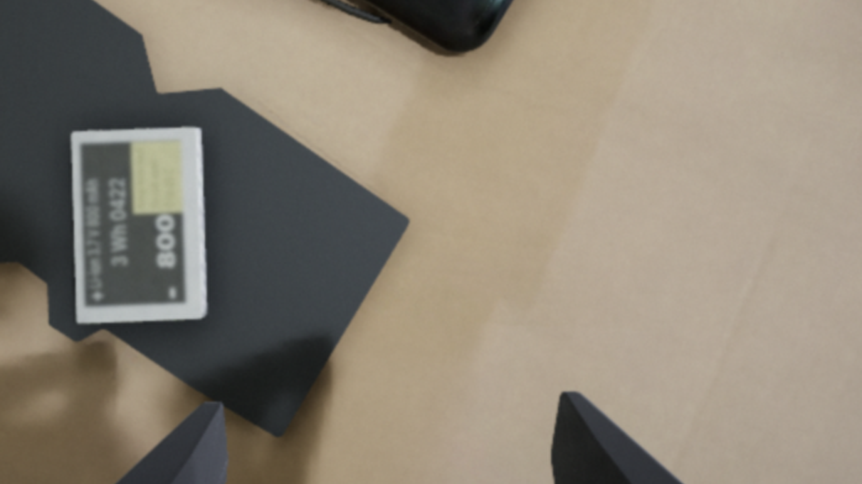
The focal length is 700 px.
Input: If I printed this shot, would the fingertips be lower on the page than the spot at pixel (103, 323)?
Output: yep
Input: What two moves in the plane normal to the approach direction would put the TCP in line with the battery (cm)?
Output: left: 7 cm / up: 0 cm
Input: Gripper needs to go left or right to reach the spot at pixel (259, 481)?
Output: left
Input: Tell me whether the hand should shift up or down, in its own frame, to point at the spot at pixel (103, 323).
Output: down
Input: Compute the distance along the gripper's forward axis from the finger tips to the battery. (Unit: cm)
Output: 8 cm
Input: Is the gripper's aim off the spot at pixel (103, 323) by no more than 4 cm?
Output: nope
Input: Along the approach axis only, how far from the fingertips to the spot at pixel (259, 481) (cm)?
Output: 6 cm
